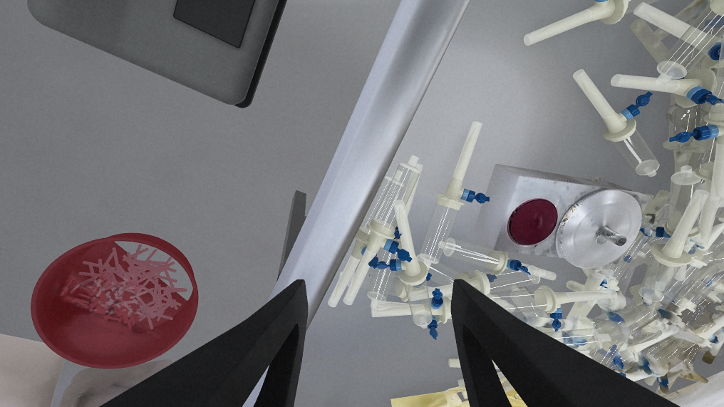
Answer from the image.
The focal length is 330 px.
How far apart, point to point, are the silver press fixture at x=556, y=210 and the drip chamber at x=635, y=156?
Between the silver press fixture at x=556, y=210 and the drip chamber at x=635, y=156, the distance is 7.2 centimetres.

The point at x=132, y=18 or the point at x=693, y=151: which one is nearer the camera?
Of the point at x=132, y=18 and the point at x=693, y=151, the camera is closer to the point at x=693, y=151.

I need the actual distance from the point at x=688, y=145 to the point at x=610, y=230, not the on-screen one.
Straight-line distance, the point at x=688, y=145 to the point at x=610, y=230: 7.7 centimetres.

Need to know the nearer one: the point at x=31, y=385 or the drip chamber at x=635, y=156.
Of the point at x=31, y=385 and the drip chamber at x=635, y=156, the lower depth value goes to the drip chamber at x=635, y=156.

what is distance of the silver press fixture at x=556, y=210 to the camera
From the lens, the silver press fixture at x=556, y=210 is about 19.9 centimetres away.

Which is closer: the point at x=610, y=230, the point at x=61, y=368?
Comparing the point at x=610, y=230 and the point at x=61, y=368, the smaller distance from the camera belongs to the point at x=610, y=230.

